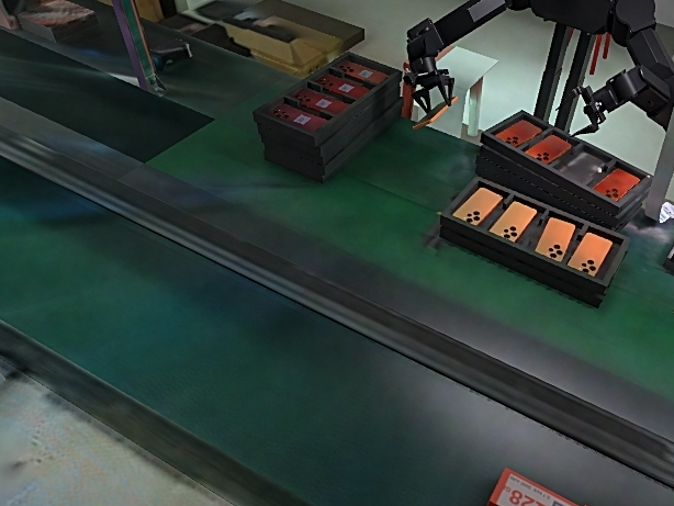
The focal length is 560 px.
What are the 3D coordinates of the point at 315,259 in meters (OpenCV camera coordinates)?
(-0.046, 0.025, 1.544)

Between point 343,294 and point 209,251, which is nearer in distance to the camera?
point 343,294

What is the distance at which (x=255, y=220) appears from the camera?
1.67m

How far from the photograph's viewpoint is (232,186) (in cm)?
178.7

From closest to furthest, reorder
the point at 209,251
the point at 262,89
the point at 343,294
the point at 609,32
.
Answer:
1. the point at 343,294
2. the point at 209,251
3. the point at 609,32
4. the point at 262,89

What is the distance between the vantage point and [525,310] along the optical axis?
138.2cm

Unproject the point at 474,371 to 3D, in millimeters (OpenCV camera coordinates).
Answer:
(321, 275, 1246)

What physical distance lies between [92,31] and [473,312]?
195.5 centimetres

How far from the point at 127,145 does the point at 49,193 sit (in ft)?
0.93

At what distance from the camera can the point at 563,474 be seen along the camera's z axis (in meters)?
1.05

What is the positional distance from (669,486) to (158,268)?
1.31 meters

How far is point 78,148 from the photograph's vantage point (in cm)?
193.4

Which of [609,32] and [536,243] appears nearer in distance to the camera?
[536,243]

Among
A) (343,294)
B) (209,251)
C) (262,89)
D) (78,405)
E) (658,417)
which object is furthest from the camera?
(262,89)

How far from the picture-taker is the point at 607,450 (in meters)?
1.08

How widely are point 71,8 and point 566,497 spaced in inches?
99.11

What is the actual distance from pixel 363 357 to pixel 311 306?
7.81 inches

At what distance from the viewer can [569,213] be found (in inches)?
62.56

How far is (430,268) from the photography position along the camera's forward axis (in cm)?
150.5

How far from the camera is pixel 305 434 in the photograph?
1169 millimetres

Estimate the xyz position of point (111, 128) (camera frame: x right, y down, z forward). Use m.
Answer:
(-0.690, -0.375, 2.015)

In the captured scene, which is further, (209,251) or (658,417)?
(209,251)

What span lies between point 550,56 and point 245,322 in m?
1.49
